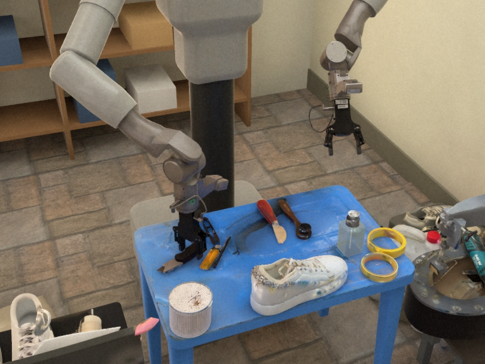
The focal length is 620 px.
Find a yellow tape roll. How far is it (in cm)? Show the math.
Pixel: (395, 266)
Edges: (361, 264), (397, 270)
Apparent size = sqrt((397 - 361)^2 + (270 - 264)^2) = 36 px
True size ≈ 9.1 cm
Depth = focal length * true size / apparent size = 620 * 9.1 / 36 = 156.7 cm
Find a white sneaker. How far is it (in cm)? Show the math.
Pixel: (294, 278)
Edges: (291, 257), (303, 302)
Apparent size = sqrt((303 - 291)^2 + (302 - 257)^2) = 47 px
True size ≈ 11.6 cm
Depth = focal length * true size / apparent size = 620 * 11.6 / 47 = 153.0 cm
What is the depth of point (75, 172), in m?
2.879
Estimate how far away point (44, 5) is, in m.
2.543
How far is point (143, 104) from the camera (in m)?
2.977
